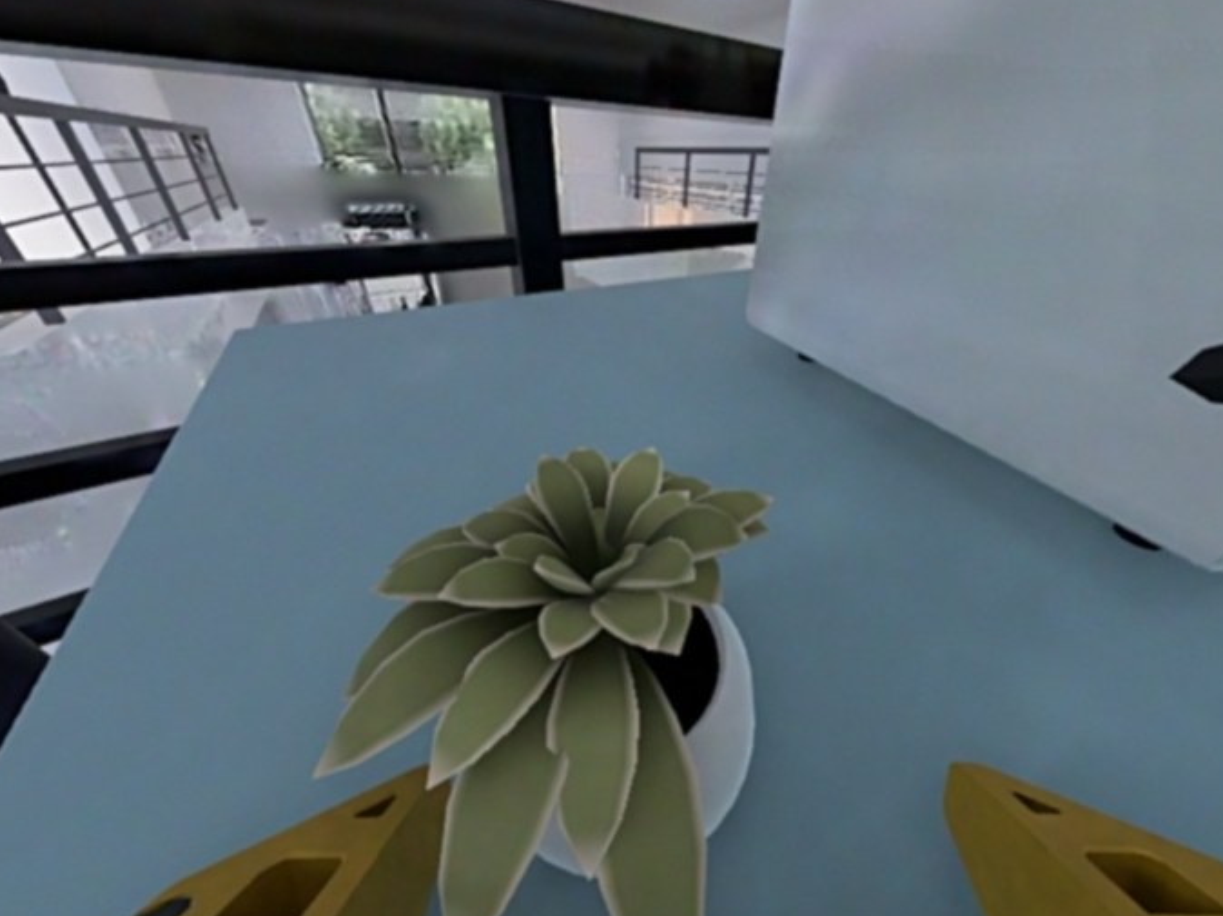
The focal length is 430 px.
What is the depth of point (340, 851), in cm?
6.2
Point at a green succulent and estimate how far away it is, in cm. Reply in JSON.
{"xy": [536, 633], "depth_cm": 7.1}
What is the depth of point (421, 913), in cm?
7.4
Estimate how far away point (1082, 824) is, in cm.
6.7
